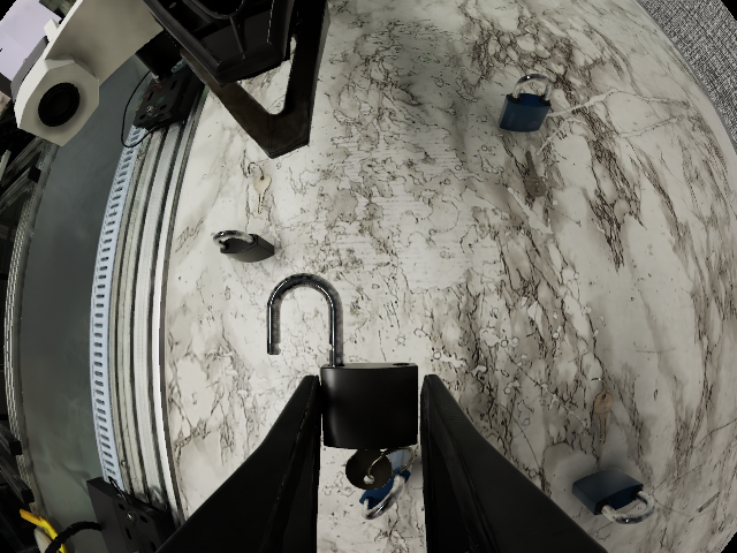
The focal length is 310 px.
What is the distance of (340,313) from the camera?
0.10 m

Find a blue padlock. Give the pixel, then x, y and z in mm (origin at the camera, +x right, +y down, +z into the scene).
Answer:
(521, 119), at (122, -125, 203)

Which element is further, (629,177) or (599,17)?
(599,17)

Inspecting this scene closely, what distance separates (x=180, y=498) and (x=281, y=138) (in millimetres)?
327

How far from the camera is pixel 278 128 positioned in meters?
0.09

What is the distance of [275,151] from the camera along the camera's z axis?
8.9 cm

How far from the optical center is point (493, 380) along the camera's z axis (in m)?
0.19

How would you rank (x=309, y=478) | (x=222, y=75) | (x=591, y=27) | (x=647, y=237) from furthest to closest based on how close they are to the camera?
(x=591, y=27) > (x=647, y=237) > (x=309, y=478) > (x=222, y=75)

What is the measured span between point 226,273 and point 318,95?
18.4 centimetres

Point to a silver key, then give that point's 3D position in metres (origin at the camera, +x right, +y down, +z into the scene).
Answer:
(258, 186), at (-0.093, -0.076, 0.242)

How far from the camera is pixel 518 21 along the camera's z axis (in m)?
0.25

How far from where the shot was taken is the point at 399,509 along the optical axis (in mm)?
179

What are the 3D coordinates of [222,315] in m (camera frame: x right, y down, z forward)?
(-0.116, 0.031, 0.226)

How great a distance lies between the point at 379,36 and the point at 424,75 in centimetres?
8.5

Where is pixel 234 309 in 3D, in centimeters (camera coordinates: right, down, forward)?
(-10.5, 2.6, 22.6)

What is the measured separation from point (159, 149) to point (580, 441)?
49.9 cm

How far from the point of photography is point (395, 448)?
9.4 cm

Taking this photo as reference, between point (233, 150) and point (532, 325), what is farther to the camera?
point (233, 150)

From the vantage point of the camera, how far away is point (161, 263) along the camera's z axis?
24.6cm
